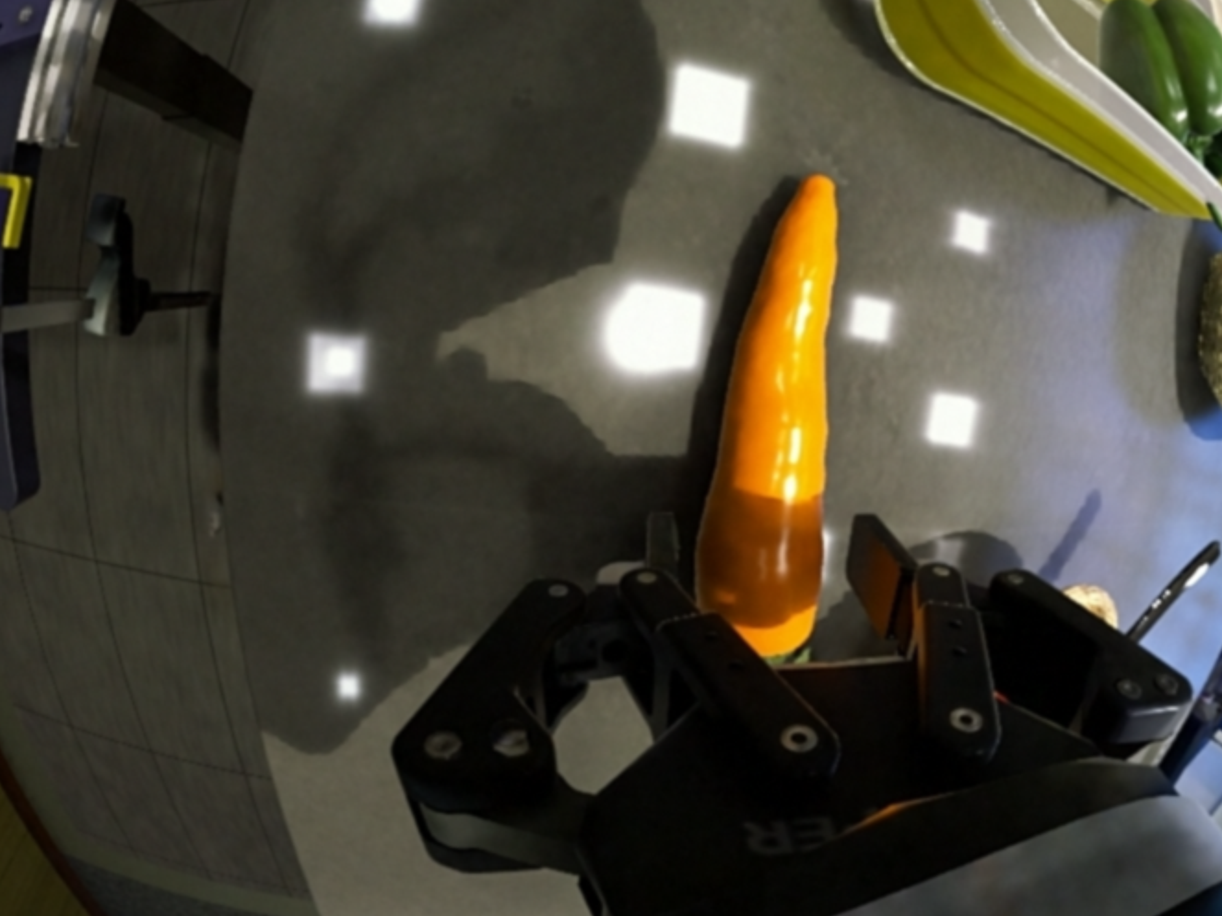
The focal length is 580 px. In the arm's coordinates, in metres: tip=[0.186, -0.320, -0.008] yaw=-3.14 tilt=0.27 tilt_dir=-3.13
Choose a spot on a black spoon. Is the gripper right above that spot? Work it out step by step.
Black spoon: at (1149, 620)
Going straight down, the gripper lands at: (742, 520)
Gap right in the image ≈ 0.195 m
Gap up in the image ≈ -0.055 m
Image right, in the arm's axes = (cos(yaw), sin(yaw)) = (cos(-3.14), sin(-3.14)) = (-1.000, -0.002)
Image up, in the arm's axes = (-sin(yaw), cos(yaw)) = (0.002, -1.000)
Move = gap right × image right + gap up × image up = 0.195 × (-1.000, -0.002) + (-0.055) × (0.002, -1.000) = (-0.195, 0.055) m
Target = tip + move = (0.186, -0.320) + (-0.195, 0.055) = (-0.009, -0.265) m
Length of the move = √((-0.195)² + 0.055²) = 0.203 m
Lined up (within 0.02 m)? 0.203 ≥ 0.02, so no
